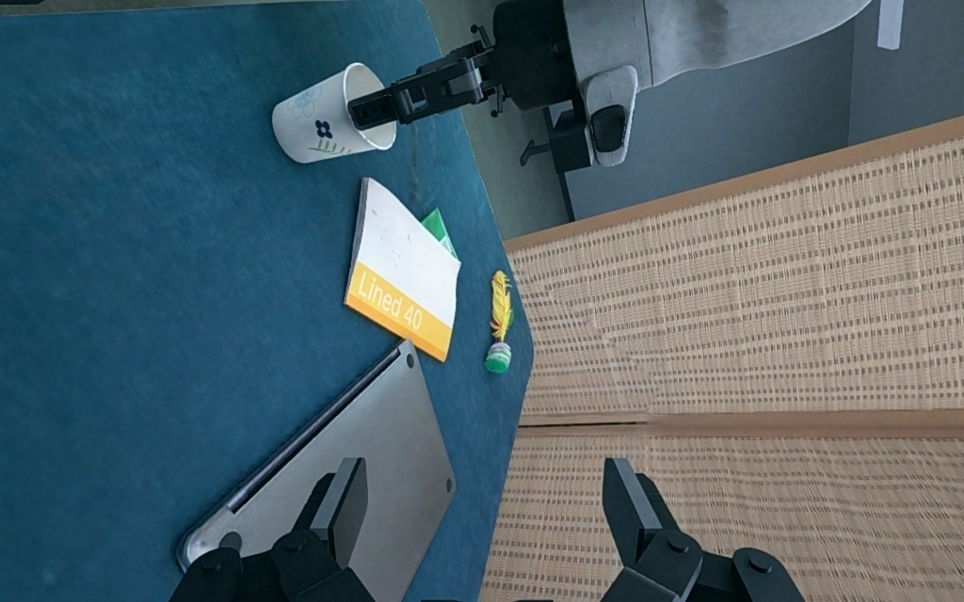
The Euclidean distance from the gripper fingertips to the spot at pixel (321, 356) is twenty-eight centimetres.
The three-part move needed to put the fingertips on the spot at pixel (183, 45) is twenty-one centimetres left, nineteen centimetres up and twenty-one centimetres forward.
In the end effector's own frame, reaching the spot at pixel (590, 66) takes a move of seven centimetres right, seventeen centimetres up and eighteen centimetres forward.
